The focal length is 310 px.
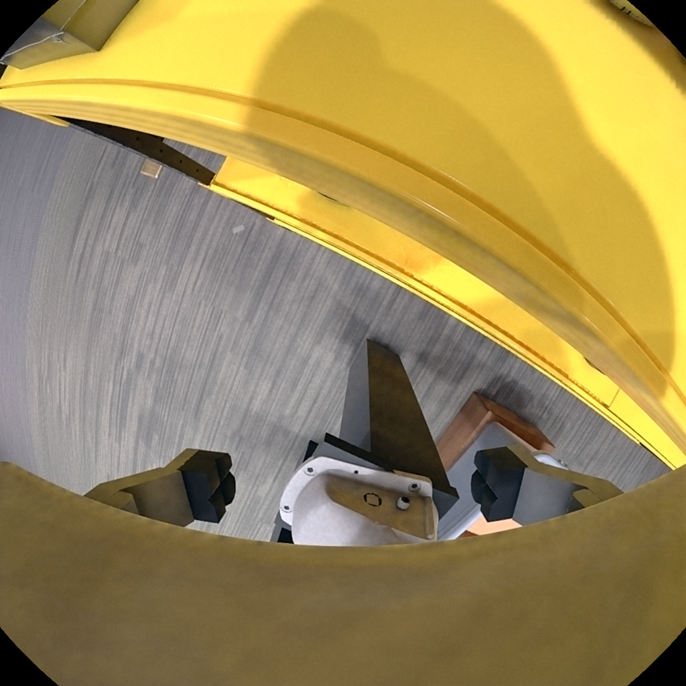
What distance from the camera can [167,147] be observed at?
11.92 inches

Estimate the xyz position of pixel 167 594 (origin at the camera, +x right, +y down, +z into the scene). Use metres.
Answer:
(-0.022, 0.031, 0.024)

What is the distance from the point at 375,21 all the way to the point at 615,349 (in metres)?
0.131

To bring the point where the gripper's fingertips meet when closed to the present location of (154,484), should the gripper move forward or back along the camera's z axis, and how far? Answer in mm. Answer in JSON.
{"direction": "back", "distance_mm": 26}

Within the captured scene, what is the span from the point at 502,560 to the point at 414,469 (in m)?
0.418

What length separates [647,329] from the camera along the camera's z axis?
71 millimetres

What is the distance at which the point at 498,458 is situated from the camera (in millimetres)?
75

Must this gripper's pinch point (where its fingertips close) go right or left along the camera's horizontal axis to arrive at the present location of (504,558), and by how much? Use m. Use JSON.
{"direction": "right", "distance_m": 0.019}

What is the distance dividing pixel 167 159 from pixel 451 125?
1.371 ft

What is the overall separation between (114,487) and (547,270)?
128 millimetres

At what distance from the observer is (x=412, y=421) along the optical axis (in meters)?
0.584

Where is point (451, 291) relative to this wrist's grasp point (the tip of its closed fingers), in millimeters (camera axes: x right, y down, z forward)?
(172, -125, 382)

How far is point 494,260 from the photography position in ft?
0.257

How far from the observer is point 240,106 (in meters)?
0.066

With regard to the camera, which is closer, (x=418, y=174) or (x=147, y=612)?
(x=147, y=612)

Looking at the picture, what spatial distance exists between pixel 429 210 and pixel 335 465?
335 millimetres

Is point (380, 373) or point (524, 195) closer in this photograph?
point (524, 195)

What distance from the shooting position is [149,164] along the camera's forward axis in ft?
3.378

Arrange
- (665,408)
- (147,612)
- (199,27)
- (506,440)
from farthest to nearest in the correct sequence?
1. (506,440)
2. (665,408)
3. (199,27)
4. (147,612)

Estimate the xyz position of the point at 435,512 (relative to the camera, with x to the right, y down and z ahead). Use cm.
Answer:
(12.3, 22.5, 35.3)

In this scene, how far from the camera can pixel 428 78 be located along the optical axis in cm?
6.1

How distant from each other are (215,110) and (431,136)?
62mm

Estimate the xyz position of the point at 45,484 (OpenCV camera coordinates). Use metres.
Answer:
(-0.065, 0.031, 0.039)

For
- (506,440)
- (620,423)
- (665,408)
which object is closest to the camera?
(665,408)

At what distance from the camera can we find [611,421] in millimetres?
926

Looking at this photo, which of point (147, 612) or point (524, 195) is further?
point (524, 195)

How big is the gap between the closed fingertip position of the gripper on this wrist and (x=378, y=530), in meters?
0.252
